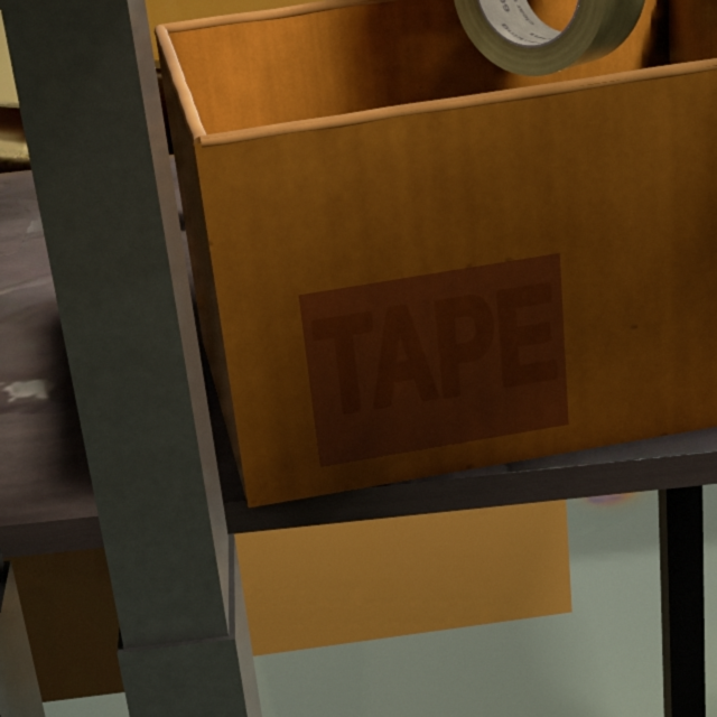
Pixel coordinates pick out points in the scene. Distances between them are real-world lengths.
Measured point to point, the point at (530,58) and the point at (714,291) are 188 millimetres apart.
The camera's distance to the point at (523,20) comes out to 1120 millimetres.
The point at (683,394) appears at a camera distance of 1046 millimetres.
